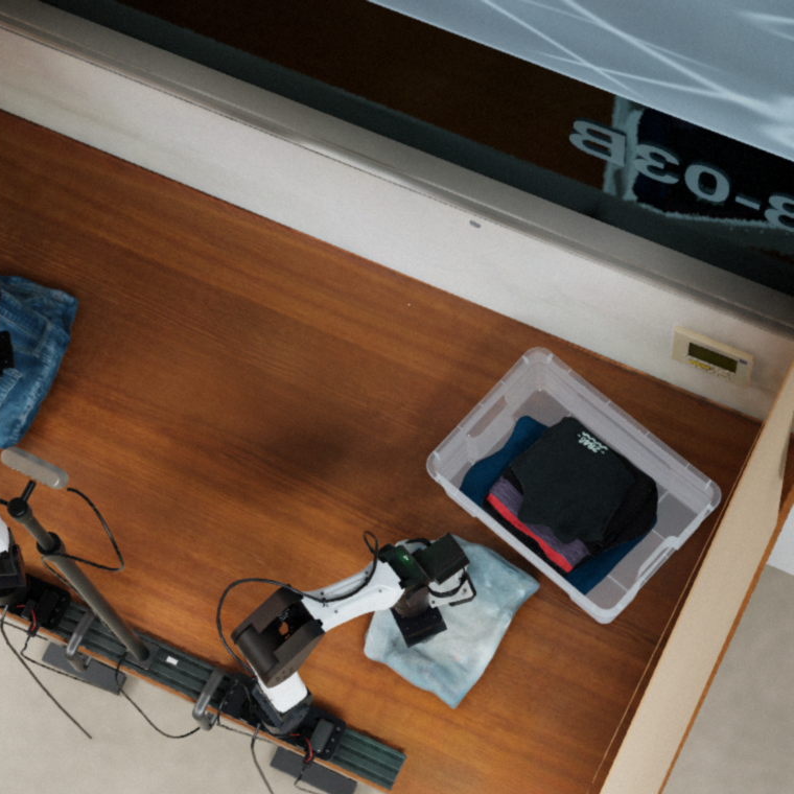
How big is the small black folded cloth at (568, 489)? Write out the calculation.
Physical size ≈ 17.2 cm
Opposite edges: (528, 449), (605, 526)
Size in pixels = √((605 − 528)² + (526 − 449)²) = 109 px
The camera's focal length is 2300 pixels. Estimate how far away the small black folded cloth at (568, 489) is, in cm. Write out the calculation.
Depth = focal length × physical size ÷ size in pixels = 2300 × 17.2 ÷ 109 = 362.9 cm
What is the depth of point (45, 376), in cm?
382.1
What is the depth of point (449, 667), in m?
3.608
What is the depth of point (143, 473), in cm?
380.2
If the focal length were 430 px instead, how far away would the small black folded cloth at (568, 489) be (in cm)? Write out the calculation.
Depth = focal length × physical size ÷ size in pixels = 430 × 17.2 ÷ 109 = 67.9 cm
